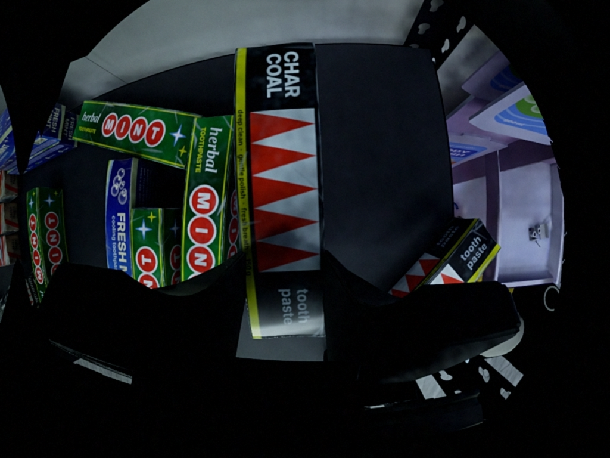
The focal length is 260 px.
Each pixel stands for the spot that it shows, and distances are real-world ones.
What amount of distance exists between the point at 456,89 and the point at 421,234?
28.3 cm

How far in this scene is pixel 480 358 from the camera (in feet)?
0.577

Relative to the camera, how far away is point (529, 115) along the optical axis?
0.178 meters

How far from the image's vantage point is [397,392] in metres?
0.068

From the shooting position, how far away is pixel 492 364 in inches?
35.28

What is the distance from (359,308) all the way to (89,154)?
36.4 cm

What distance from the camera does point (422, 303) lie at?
0.037 metres

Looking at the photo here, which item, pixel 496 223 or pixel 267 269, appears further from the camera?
pixel 496 223

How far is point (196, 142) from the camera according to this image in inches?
7.45

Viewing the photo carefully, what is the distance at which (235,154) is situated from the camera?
129 millimetres

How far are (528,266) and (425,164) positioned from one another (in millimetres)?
508

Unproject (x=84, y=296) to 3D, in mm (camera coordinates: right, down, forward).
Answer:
(-37, 11, 32)

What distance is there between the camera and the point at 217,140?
0.188 metres

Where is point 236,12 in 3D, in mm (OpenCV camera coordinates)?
(-64, -202, 181)

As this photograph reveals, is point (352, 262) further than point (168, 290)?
Yes

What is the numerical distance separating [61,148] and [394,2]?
42.8cm

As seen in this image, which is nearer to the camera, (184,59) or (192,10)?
(192,10)
